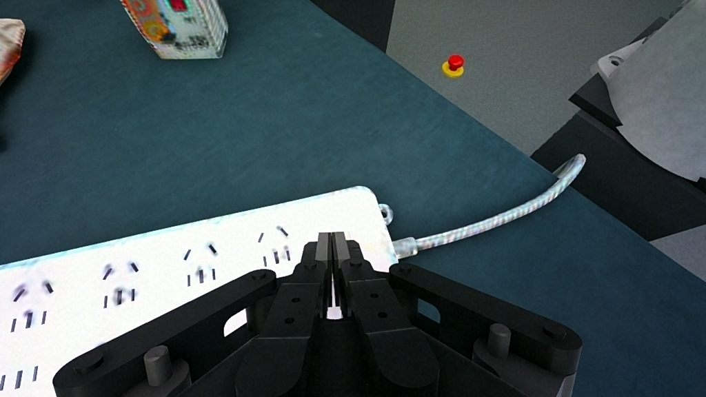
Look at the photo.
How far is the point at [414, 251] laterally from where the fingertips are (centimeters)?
right 5.4 centimeters
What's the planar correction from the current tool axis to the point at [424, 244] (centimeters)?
right 6.2 centimeters; down 1.1 centimeters
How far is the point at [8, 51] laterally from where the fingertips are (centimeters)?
left 26.7 centimeters
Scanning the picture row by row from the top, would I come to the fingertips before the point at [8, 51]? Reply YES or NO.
NO
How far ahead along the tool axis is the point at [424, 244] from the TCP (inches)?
1.4 inches
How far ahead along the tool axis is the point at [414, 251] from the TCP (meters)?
0.031 meters
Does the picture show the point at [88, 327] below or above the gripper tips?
below
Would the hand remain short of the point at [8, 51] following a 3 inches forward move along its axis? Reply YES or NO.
YES
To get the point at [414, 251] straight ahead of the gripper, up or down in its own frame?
down
